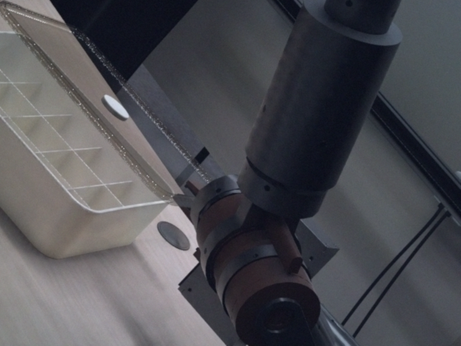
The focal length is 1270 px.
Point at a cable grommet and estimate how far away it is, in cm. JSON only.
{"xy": [173, 235], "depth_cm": 155.6}
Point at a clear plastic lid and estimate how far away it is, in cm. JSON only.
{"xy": [67, 54], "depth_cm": 140.1}
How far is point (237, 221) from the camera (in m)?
0.961
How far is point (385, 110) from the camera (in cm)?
207.9
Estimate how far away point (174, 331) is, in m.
1.382
